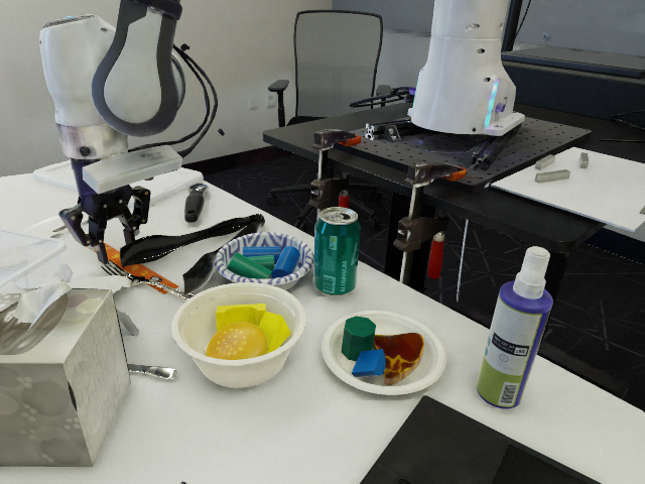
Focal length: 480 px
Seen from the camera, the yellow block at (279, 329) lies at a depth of 0.570m.
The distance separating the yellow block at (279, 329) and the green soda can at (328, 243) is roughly 0.149m.
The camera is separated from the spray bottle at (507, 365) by 0.503m.
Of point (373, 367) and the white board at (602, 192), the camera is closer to point (373, 367).
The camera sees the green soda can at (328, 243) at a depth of 0.663m.
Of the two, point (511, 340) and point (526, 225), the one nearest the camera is point (511, 340).
